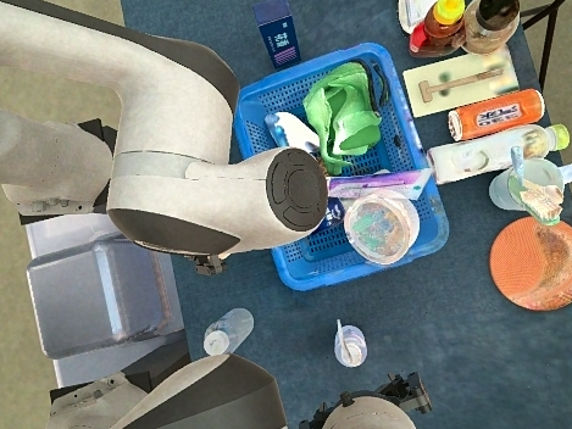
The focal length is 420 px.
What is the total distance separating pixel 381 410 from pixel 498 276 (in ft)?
1.567

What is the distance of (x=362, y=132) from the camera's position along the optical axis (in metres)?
0.698

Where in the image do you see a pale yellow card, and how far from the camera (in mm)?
(489, 72), 718 mm

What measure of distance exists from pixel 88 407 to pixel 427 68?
2.745 feet

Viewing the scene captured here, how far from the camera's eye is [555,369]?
0.698 meters

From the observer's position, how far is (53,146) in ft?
2.194

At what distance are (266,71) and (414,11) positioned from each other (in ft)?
0.920

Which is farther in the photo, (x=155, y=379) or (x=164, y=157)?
(x=155, y=379)

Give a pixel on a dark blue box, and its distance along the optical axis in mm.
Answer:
(278,32), 658 mm

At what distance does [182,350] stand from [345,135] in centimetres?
64.7

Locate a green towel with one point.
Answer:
(338, 113)

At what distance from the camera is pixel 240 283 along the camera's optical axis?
2.542 ft

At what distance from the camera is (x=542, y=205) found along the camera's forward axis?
1.914ft

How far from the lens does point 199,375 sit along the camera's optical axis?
26.6 centimetres

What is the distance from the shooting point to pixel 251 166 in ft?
1.066

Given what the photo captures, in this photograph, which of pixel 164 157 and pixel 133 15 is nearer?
pixel 164 157

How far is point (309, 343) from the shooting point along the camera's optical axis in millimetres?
753

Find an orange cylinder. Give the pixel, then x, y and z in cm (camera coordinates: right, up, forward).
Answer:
[506,111], at (35.9, 16.8, 67.4)

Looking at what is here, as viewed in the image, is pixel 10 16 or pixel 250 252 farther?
pixel 250 252

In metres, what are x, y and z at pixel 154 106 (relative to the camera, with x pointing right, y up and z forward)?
(-0.103, 0.085, 0.324)

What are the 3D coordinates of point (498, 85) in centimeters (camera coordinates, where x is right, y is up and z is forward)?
(37.4, 22.7, 73.0)
